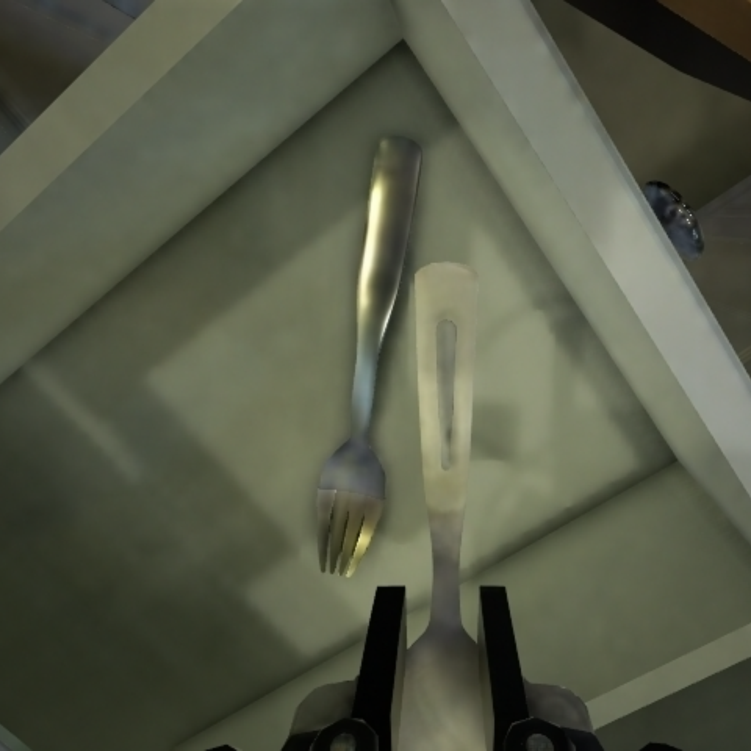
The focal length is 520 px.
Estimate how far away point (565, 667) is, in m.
0.192
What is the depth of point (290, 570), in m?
0.277
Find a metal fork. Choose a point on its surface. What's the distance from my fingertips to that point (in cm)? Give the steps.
Where the fingertips would meet: pixel (444, 615), depth: about 13.5 cm
Metal fork: pixel (343, 471), depth: about 25.5 cm
Ahead = object depth - fingertip depth = 25.5 - 13.5 = 12.0 cm
Right of the fingertips: about -5.0 cm
Down from the fingertips: about -1.5 cm
Straight-line distance = sqrt(ahead^2 + right^2 + down^2) = sqrt(12.0^2 + (-5.0)^2 + (-1.5)^2) = 13.1 cm
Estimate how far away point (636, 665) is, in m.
0.175
